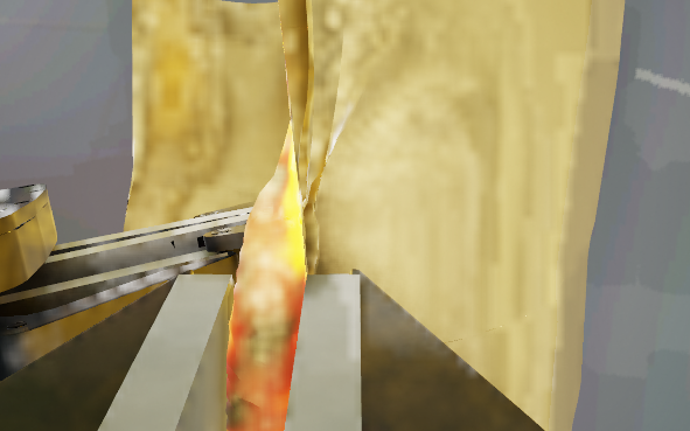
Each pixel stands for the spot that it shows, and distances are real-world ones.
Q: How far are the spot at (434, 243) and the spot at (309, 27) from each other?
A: 3.7 centimetres
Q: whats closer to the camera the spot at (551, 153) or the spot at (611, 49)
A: The spot at (551, 153)
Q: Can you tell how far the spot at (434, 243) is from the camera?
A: 10.8 centimetres
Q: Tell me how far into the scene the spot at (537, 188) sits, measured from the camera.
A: 12.3 centimetres
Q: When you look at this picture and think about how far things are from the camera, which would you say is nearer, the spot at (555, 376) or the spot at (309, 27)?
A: The spot at (309, 27)
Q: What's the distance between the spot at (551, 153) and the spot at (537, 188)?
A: 0.7 centimetres
